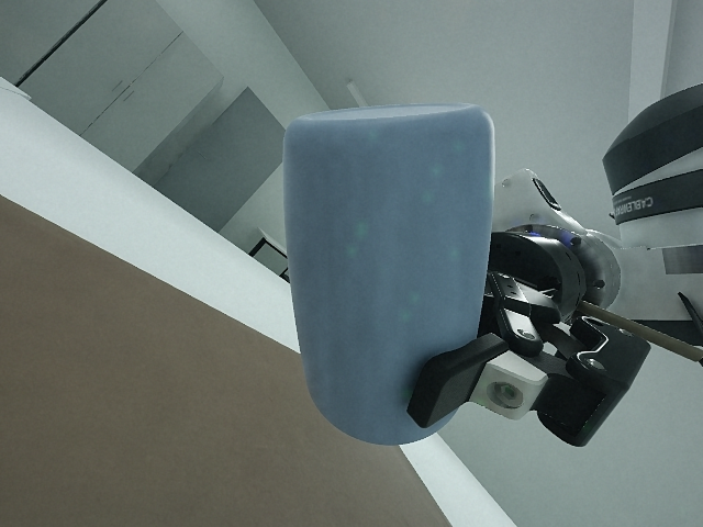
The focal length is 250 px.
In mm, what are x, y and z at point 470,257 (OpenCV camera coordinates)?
(29, -1, 62)

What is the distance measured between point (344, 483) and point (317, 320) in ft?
1.383

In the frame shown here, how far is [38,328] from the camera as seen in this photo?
242mm

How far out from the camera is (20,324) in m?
0.233

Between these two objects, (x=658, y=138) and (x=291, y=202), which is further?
(x=658, y=138)

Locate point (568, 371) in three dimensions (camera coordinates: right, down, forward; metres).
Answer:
(0.070, 0.035, 0.081)

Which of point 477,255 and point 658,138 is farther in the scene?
point 658,138

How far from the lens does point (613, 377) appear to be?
0.242 ft

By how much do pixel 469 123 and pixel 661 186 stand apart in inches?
9.13

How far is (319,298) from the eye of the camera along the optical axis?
6.9cm

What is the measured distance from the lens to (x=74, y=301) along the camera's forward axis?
0.972 feet

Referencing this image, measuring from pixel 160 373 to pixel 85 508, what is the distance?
14.5 cm

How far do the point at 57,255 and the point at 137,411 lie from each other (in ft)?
0.847

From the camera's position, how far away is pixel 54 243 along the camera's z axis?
34.7 centimetres

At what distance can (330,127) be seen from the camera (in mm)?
51

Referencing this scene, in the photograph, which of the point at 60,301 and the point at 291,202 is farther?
the point at 60,301

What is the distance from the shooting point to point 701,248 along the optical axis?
16.4 centimetres
